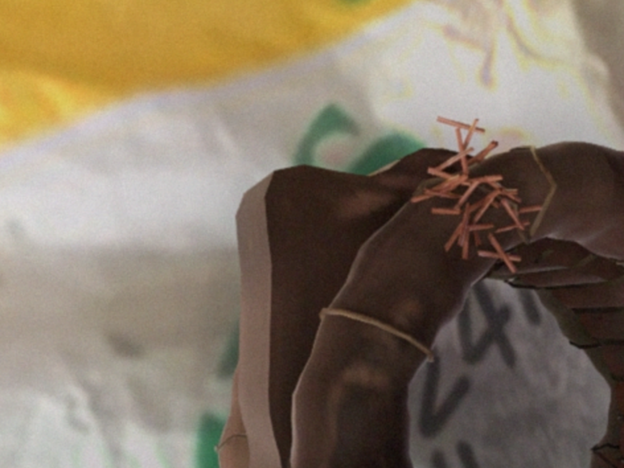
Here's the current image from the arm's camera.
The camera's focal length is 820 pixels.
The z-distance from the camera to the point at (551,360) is 0.220 meters.
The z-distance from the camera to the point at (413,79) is 0.205 meters.
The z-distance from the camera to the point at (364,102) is 0.198 meters.
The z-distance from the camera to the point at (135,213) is 0.174 meters.
